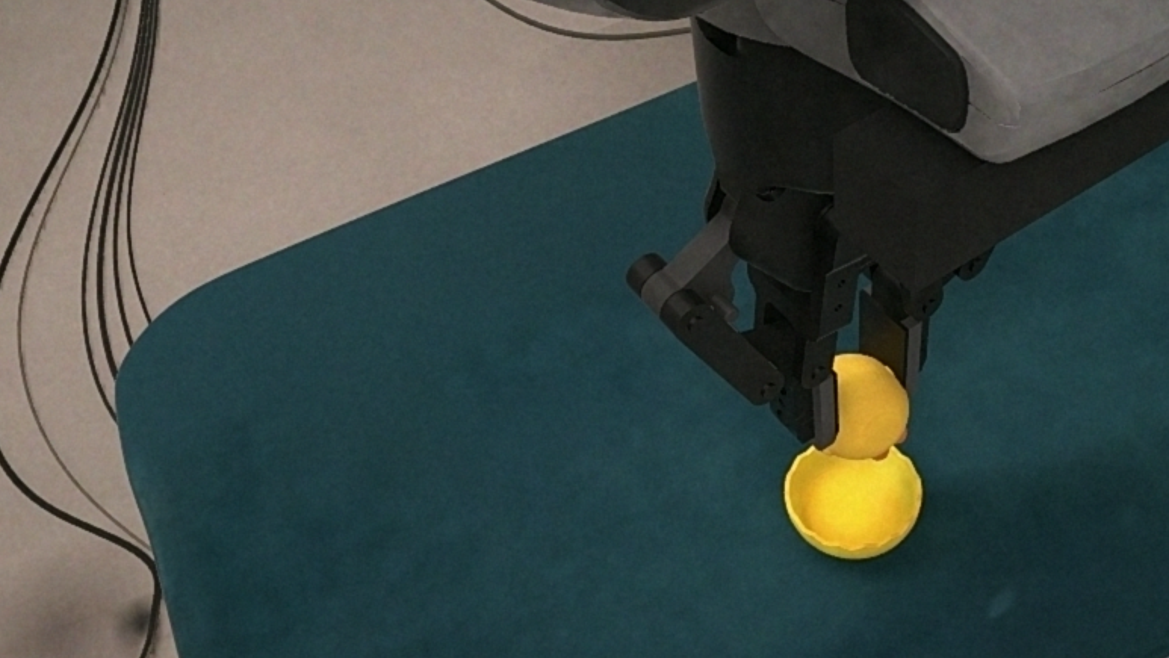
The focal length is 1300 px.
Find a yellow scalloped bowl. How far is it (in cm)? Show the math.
Pixel: (837, 512)
Opposite edges: (786, 502), (920, 502)
Span in pixels = 920 - 786 = 134 px
Physical span ≈ 4.6 cm
Depth = focal length * physical span / span in pixels = 1300 * 4.6 / 134 = 44.6 cm
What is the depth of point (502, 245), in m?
0.590
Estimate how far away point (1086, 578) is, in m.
0.444
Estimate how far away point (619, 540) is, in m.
0.478
